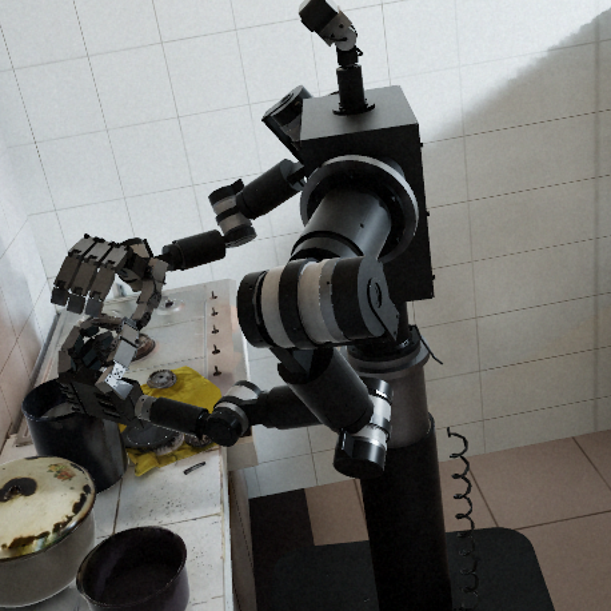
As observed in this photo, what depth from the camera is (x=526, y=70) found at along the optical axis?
7.574 feet

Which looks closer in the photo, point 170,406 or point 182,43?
point 170,406

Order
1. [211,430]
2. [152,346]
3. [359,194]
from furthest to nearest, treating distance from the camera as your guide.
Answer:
[152,346]
[211,430]
[359,194]

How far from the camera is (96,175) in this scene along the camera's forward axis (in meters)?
2.29

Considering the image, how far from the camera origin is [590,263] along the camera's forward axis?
2599 millimetres

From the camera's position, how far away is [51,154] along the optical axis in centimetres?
225.4

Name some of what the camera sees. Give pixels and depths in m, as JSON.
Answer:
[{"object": "black pot", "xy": [115, 574], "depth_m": 1.336}, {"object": "cream enamel lid", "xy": [28, 491], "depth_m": 1.350}]

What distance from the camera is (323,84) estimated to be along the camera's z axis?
2260 millimetres

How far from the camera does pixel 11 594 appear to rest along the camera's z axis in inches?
51.31

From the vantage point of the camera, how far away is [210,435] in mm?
1346

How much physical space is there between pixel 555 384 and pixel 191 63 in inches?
63.97

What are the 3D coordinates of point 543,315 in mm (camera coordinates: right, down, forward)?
(791, 33, 2661)

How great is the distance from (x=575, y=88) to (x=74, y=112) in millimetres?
1450

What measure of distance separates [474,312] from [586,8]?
0.97 m

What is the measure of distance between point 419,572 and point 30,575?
73.9 cm

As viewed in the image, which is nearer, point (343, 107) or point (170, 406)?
point (343, 107)

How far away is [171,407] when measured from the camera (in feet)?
4.43

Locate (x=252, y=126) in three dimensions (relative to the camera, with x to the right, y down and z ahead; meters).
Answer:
(-0.152, -0.516, 2.286)
